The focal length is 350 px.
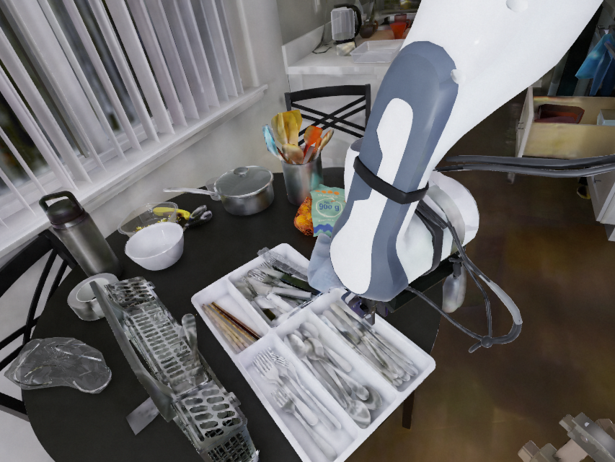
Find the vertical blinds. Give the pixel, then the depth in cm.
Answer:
[205, 36], 153.4 cm

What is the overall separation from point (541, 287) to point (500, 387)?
614 millimetres

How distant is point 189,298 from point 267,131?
20.60 inches

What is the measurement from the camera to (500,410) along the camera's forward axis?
4.173ft

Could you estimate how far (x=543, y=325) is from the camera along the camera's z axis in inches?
59.54

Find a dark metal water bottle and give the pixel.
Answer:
(86, 240)

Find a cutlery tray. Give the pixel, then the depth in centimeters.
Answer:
(241,309), 85.3 centimeters

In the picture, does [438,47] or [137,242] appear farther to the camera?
[137,242]

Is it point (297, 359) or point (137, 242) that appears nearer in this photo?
point (297, 359)

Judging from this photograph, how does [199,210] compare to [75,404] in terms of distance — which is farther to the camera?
[199,210]

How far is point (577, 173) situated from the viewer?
0.223 meters

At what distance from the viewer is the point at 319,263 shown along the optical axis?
0.871 metres

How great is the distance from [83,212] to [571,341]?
1.839 meters

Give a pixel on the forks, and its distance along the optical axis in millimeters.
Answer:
(332,454), 581 millimeters

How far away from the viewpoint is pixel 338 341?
709 millimetres

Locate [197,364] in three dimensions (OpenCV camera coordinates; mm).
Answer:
(-190, 231, 603)

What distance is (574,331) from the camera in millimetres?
1472

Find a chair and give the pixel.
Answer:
(11, 270)

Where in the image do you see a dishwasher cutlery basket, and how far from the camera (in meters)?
[196,419], 0.593 meters

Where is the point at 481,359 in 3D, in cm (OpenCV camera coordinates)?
(72.7, 53.2, 143.2)

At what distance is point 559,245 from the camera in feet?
6.132

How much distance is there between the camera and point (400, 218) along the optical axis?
0.963 ft

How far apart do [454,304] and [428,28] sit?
0.864m
